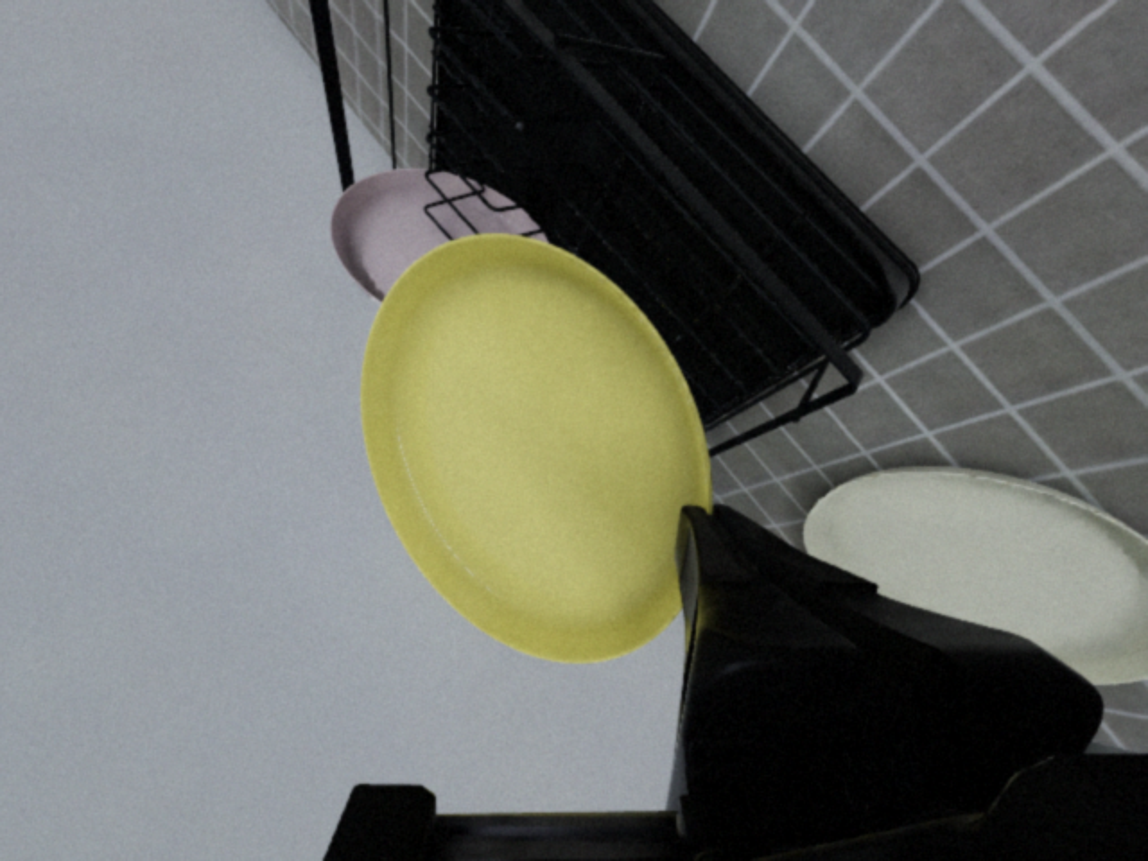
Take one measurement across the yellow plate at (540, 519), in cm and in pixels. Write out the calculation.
Real size ≈ 18.0 cm
Opposite edges: (436, 247), (637, 649)
Size in pixels = √((637 − 436)² + (649 − 247)²) = 449 px
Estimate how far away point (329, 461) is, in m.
0.332
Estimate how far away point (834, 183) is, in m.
0.207
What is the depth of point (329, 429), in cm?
34.1
